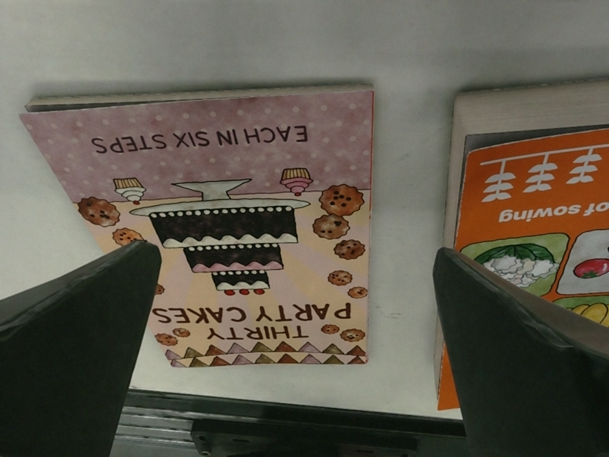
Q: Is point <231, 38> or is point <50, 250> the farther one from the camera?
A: point <50, 250>
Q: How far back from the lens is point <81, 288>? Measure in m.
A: about 0.106 metres
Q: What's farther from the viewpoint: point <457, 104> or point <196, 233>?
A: point <196, 233>
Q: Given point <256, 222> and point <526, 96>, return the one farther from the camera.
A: point <256, 222>
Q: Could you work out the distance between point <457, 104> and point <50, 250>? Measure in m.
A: about 0.218 metres
